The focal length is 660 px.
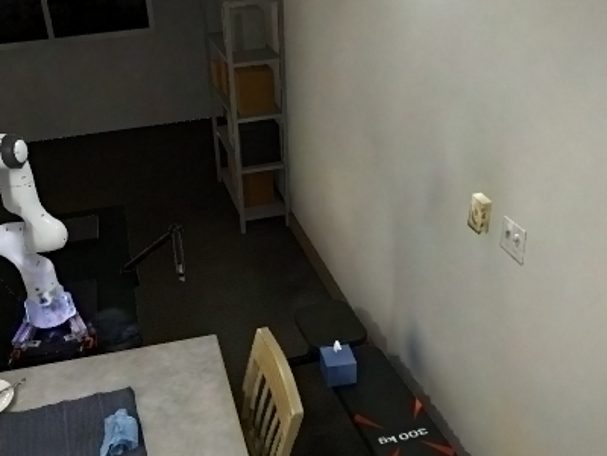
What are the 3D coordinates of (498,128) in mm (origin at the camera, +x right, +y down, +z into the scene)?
(546, -277, 1937)

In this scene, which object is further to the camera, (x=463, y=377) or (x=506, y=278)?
(x=463, y=377)

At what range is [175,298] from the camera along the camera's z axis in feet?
12.650

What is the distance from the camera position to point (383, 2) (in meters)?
2.585

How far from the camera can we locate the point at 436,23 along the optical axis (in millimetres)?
2205

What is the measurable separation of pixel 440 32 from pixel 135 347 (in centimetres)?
146.5

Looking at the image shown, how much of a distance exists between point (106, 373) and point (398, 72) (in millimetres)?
1512

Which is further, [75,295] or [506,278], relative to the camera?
[75,295]

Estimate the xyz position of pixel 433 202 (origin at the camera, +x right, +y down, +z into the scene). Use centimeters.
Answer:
(45.8, -8.6, 241.3)

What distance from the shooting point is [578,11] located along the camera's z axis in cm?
155.8

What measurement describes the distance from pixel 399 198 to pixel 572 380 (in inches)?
44.05

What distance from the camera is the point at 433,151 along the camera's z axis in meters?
2.355

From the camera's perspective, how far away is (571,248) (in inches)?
66.70

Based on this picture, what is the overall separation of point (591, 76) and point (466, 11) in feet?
1.894

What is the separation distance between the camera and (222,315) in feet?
12.141

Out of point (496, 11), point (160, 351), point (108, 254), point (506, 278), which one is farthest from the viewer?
point (108, 254)

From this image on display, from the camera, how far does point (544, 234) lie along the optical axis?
1.796 meters
